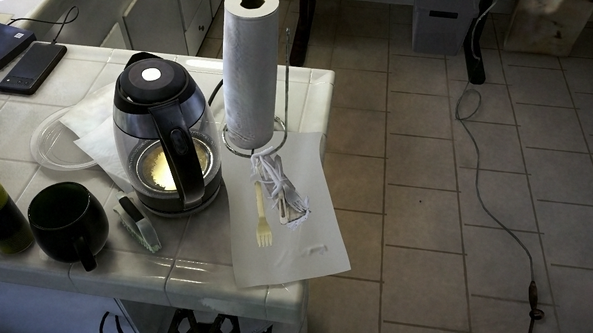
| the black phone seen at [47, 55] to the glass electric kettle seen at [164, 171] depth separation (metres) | 0.372 |
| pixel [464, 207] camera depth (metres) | 2.004 |
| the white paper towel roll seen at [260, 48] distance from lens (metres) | 0.766 |
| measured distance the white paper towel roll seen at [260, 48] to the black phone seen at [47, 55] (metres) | 0.607 |
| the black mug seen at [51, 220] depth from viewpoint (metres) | 0.777 |
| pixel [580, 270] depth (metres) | 1.818 |
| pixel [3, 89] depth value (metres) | 1.029 |
